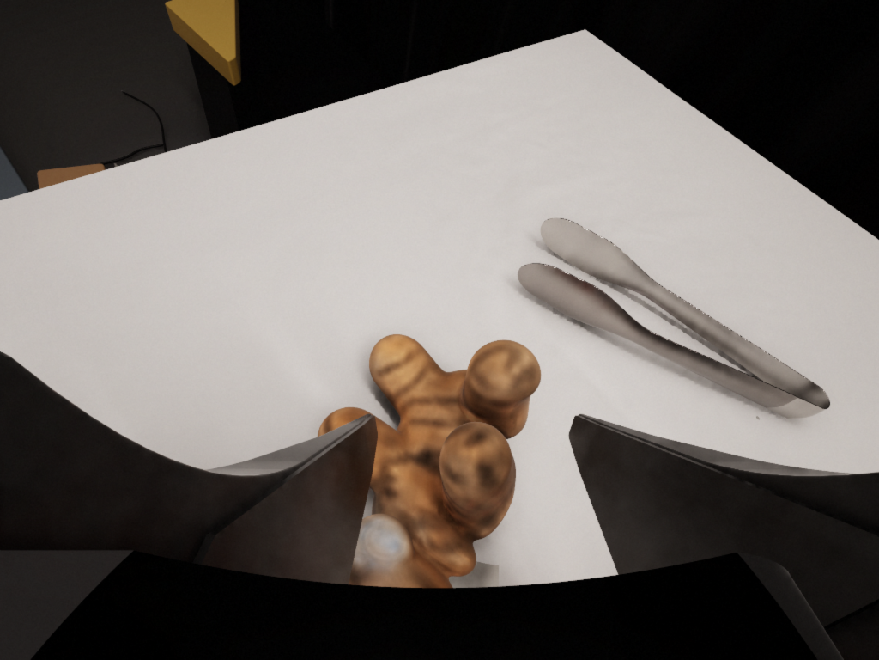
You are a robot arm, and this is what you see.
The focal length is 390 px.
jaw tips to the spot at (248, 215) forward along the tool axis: 16.7 cm.
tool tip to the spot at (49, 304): 23.4 cm.
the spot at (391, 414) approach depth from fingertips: 5.7 cm.
